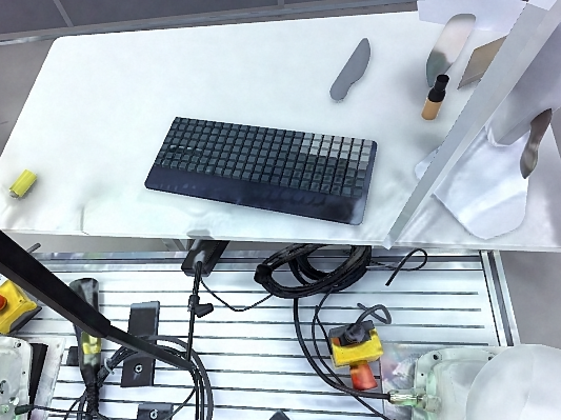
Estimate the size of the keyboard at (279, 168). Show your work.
Physical size ≈ 42.1 cm
Edge pixels: (161, 147), (369, 184)
Apparent size = √((369 - 161)² + (184 - 147)²) = 211 px
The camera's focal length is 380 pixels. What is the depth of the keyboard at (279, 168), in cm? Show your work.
Distance from the camera = focal length · physical size / apparent size = 380 · 42.1 / 211 = 75.8 cm
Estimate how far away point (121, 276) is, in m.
0.792
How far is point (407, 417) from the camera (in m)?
0.595
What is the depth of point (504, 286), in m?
0.664
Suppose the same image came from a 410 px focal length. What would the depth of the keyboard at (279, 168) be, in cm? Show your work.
Distance from the camera = focal length · physical size / apparent size = 410 · 42.1 / 211 = 81.8 cm
